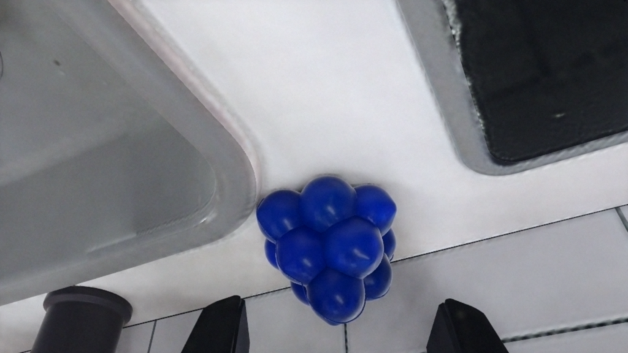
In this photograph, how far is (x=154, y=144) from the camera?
0.19 meters

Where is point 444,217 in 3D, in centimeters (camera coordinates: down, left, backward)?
(1.4, -4.5, -15.5)

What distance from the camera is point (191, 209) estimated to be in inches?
6.06

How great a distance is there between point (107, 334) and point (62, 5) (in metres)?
0.15

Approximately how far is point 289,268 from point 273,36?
64 millimetres

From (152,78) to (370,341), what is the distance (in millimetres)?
116

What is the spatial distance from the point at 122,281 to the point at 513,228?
0.15 metres

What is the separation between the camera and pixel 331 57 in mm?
105

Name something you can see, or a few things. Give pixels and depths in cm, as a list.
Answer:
- blue grapes (314, 224): 13.1 cm

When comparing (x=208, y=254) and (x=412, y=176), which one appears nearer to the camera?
(x=412, y=176)

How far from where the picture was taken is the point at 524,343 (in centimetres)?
13.9

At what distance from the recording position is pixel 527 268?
152 millimetres

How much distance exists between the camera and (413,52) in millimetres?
104

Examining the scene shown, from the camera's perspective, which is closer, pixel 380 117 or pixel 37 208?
pixel 380 117

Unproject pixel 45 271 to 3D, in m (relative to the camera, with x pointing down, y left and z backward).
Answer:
(0.037, 0.105, -0.176)

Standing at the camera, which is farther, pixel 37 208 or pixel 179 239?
pixel 37 208

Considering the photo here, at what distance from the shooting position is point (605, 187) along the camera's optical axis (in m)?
0.14

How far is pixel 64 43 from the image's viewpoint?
177mm
